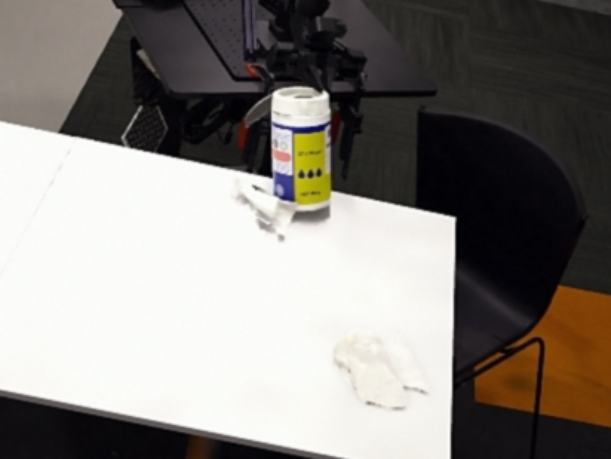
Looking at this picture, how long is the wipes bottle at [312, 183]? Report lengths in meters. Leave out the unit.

0.18

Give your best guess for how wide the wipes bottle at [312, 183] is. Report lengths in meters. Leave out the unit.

0.11

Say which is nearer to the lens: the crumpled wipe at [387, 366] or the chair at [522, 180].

crumpled wipe

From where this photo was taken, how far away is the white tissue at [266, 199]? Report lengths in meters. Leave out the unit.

2.44

